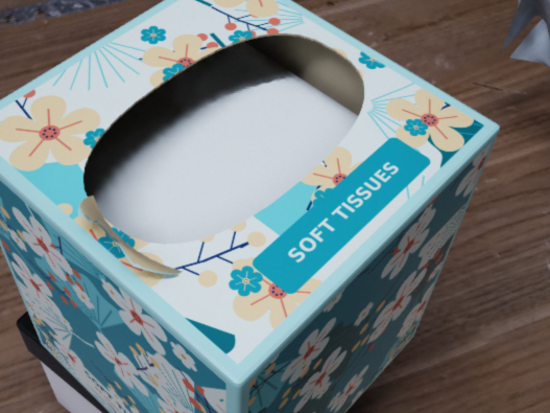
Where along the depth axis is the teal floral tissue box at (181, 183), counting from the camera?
About 9.3 inches

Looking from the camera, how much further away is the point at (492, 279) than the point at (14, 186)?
About 9.6 inches

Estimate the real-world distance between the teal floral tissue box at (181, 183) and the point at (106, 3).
About 15.3 inches

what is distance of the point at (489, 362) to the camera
About 16.3 inches

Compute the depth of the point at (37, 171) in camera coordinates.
About 8.0 inches

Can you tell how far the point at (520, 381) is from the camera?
About 16.0 inches

